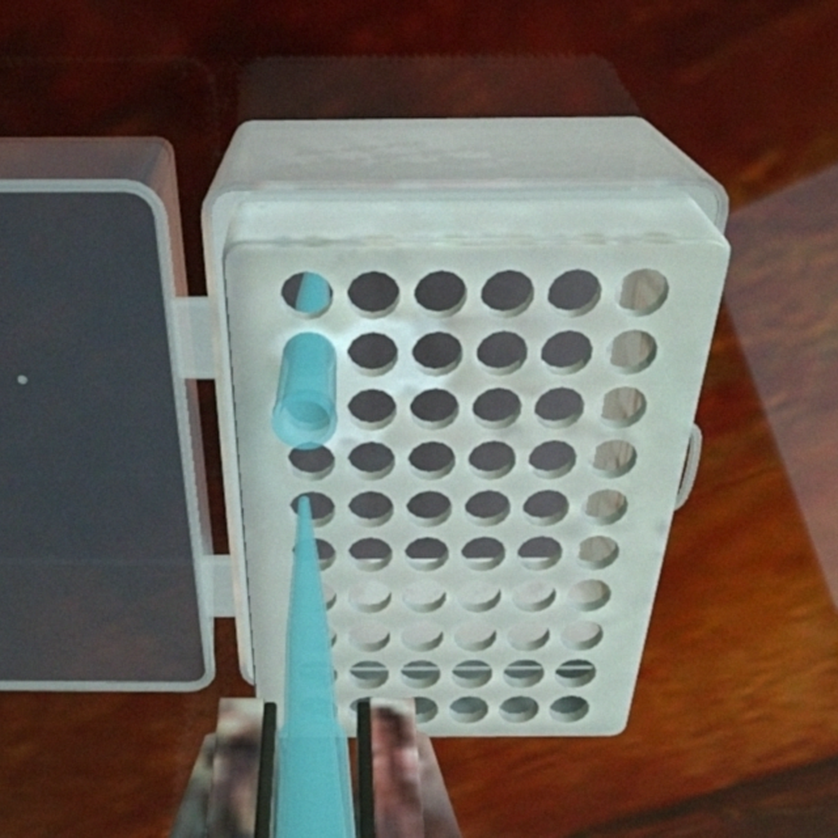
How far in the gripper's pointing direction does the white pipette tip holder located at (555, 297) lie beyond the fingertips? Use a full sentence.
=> Moving straight along its axis, the tool tip reaches the level of the white pipette tip holder located at (555, 297) after 11.9 centimeters.
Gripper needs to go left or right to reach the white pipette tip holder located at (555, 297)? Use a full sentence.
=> With the gripper as reference, the white pipette tip holder located at (555, 297) sits to the right.
